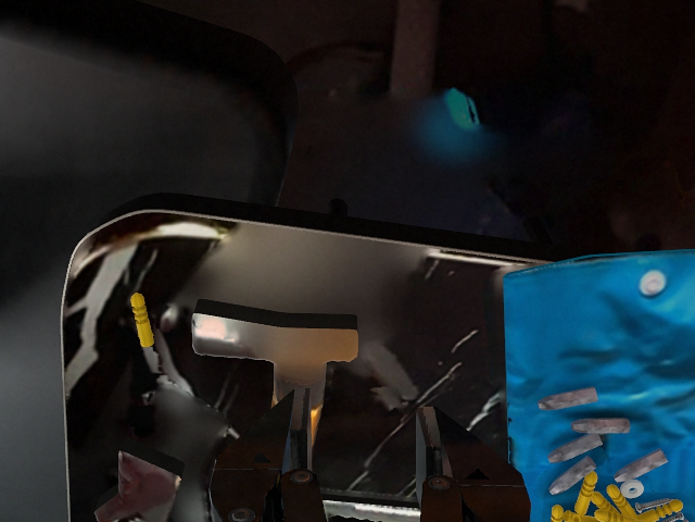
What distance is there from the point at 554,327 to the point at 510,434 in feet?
0.19

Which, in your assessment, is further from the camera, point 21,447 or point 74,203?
point 21,447

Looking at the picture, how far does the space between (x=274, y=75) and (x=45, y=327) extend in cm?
31.1

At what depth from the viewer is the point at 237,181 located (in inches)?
23.23

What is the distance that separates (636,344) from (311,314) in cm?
12.9

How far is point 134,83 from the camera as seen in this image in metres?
0.55

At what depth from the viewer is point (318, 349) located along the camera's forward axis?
268mm

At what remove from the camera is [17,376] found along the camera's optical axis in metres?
0.68

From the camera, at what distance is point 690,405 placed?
0.29 metres

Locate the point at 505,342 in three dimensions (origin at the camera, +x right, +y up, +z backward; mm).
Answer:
(64, -33, -288)

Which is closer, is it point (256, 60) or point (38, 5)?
point (38, 5)

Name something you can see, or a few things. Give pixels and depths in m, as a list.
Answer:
- yellow wall plug [675,508]: 0.316 m
- hammer [274,336]: 0.269 m

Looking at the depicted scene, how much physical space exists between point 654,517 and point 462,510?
21.9 centimetres

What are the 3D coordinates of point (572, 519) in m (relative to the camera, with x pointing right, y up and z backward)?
(0.100, -0.115, -0.318)

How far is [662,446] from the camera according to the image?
0.30m

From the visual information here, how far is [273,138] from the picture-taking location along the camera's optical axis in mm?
578

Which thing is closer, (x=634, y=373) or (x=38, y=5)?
(x=634, y=373)

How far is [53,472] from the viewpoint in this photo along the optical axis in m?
0.74
